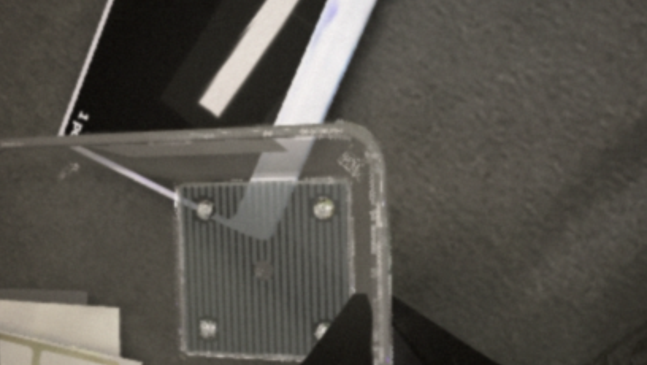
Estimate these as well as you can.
Q: What's the camera's distance to the spot at [390, 27] in inches? Roughly is fine. Don't use digits.
A: Seven inches.
Q: What's the depth to the spot at [638, 61] in inches? Roughly is fine. Don't use digits.
A: Seven inches.
Q: Find the depth of the spot at [406, 224]. (Unit: inches) Roughly is fine. Don't use digits.
A: Seven inches.
Q: Measure the spot at [606, 11] to the spot at [386, 135], straight line. (Unit: inches) Roughly is fine. Don't use digits.
A: Four inches.
Q: Depth of the spot at [319, 69] from the viewer in inches? Roughly is fine. Don't use digits.
A: Seven inches.
Q: Estimate the distance from the camera to the spot at [386, 135]. (Unit: inches) Roughly is fine. Don't use digits.
A: Seven inches.
Q: Give me the range from the camera to the spot at [268, 57]. (Unit: inches) Roughly is fine. Don't use digits.
A: Seven inches.
Q: The spot at [606, 11] is how far from the camera in inches? Roughly is fine. Don't use digits.
A: Seven inches.
